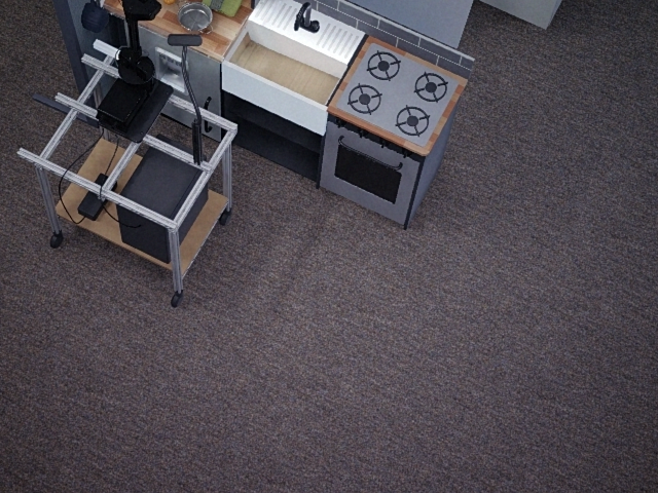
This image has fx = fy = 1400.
Estimate the distance between the camera and the silver metal pot at (x=191, y=22). Answer in metres.
4.04
In this picture, how far from the camera is the spot at pixel (x=485, y=316)? Answer in metres.
4.29
Say the depth of the oven door at (x=388, y=179). Answer in metres.
4.17
Measure the oven door at (x=388, y=179) to the silver metal pot at (x=191, y=22), straight line. Answer in metres.
0.74
